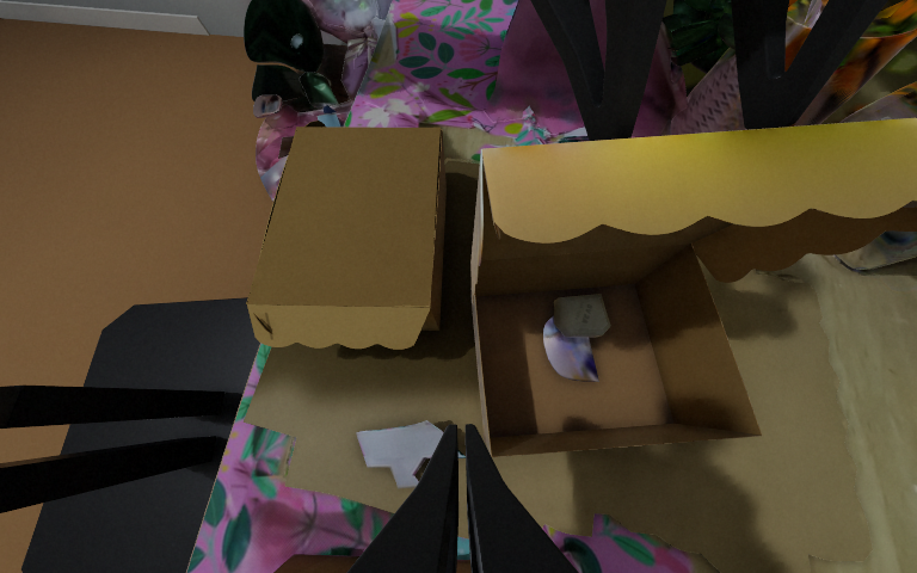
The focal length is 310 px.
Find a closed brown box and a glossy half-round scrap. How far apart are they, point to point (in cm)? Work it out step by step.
Closed brown box: at (349, 256), depth ≈ 19.7 cm
Glossy half-round scrap: at (561, 355), depth ≈ 23.5 cm
Offset across the image ≈ 16.5 cm
Depth offset = 23.5 − 19.7 = 3.8 cm
Distance = √(offset across the image² + depth offset²) = √(16.5² + 3.8²) = 16.9 cm
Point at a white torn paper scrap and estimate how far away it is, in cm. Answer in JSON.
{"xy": [386, 448], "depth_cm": 21.1}
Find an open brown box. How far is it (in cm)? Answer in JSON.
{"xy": [633, 205], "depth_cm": 8.2}
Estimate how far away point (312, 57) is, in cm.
120.2
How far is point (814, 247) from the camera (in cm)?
13.1
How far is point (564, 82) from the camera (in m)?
0.334
